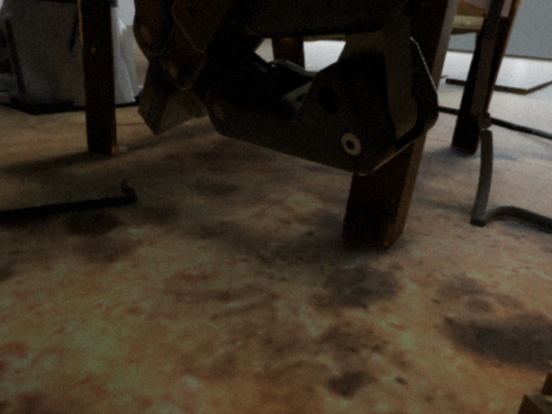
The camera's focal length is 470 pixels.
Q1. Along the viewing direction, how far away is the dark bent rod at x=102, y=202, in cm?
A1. 29.0

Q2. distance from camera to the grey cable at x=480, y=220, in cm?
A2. 29.2

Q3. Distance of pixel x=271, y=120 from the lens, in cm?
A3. 11.7

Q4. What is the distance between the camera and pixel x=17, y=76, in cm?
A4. 55.6

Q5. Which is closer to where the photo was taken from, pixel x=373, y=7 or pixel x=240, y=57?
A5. pixel x=373, y=7

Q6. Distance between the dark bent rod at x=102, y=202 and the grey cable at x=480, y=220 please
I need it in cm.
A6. 23.6

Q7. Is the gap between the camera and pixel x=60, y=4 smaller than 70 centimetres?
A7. yes

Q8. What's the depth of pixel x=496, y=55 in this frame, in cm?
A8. 47.2

